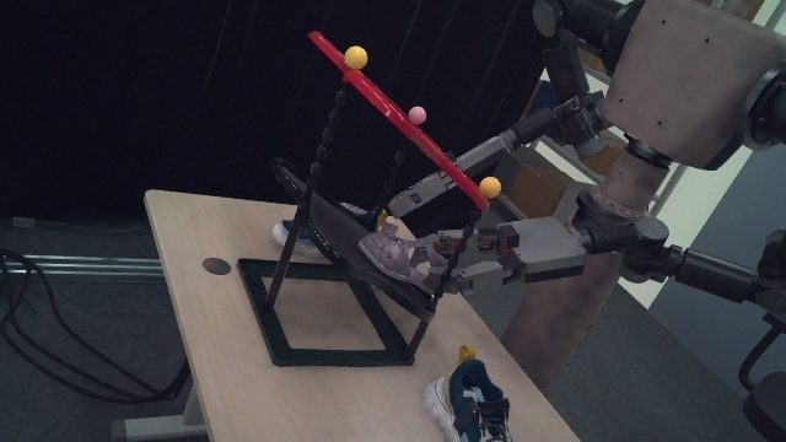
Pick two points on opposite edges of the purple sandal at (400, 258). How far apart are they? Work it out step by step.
Real span ≈ 6.7 cm
Opposite edges: (392, 277), (408, 240)
Span in the image = sqrt((408 - 392)^2 + (277 - 240)^2) = 40 px
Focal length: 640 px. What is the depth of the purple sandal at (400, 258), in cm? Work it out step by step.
Distance = focal length * real span / span in the image = 640 * 6.7 / 40 = 107.2 cm
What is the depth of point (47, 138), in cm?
192.4
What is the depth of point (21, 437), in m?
1.398
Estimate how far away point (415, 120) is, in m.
1.108
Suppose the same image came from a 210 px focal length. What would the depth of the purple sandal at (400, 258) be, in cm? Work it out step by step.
Distance = focal length * real span / span in the image = 210 * 6.7 / 40 = 35.2 cm
